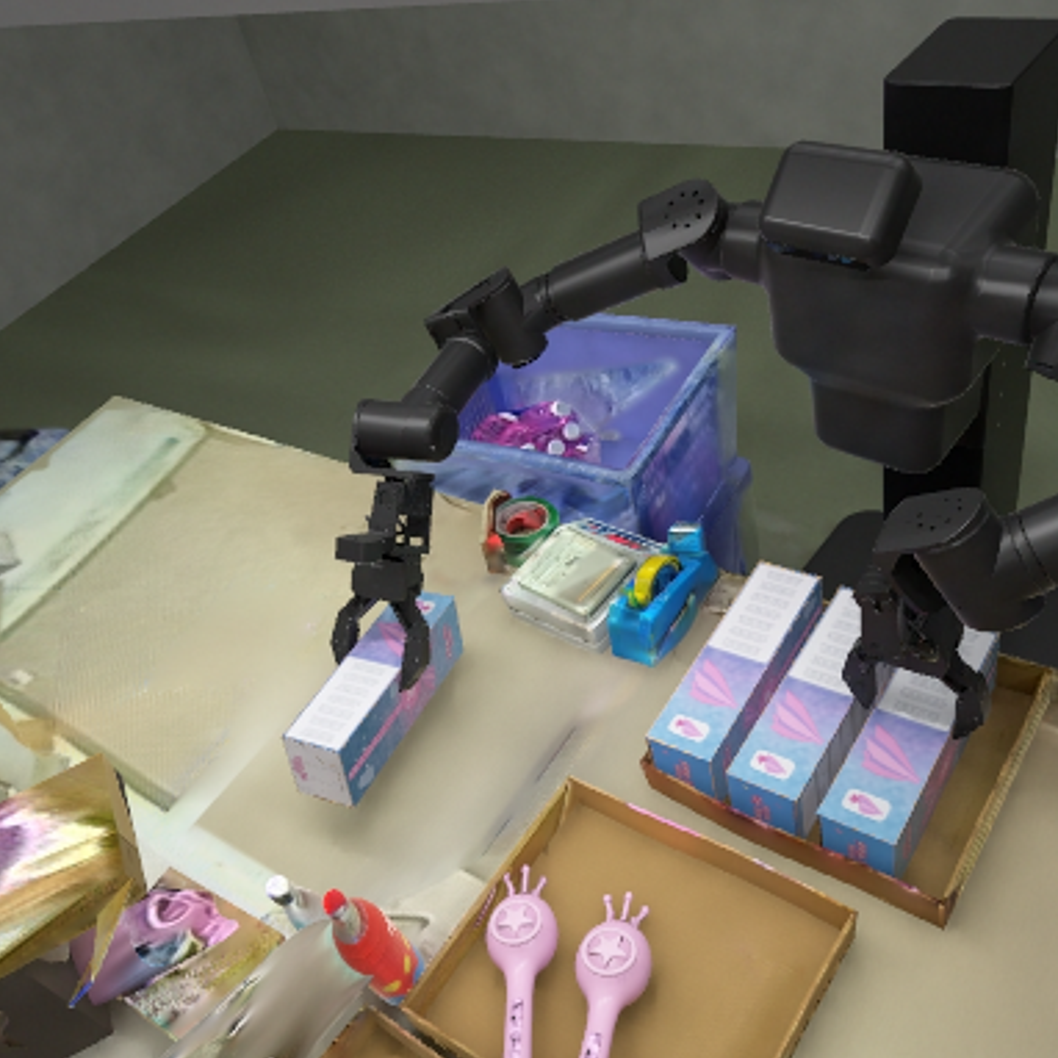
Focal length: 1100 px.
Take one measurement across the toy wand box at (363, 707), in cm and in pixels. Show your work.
Physical size ~ 33.4 cm
Edge pixels: (304, 792), (442, 595)
Size in the image = sqrt((442 - 304)**2 + (792 - 595)**2) = 241 px
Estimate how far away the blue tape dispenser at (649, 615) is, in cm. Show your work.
Physical size ~ 20.6 cm
Edge pixels: (615, 656), (705, 549)
Size in the image = sqrt((705 - 615)**2 + (656 - 549)**2) = 140 px
Distance = focal length * physical size / size in the image = 1100 * 20.6 / 140 = 161.9 cm
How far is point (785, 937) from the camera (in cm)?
120.0
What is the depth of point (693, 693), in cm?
134.2
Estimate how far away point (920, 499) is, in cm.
101.5
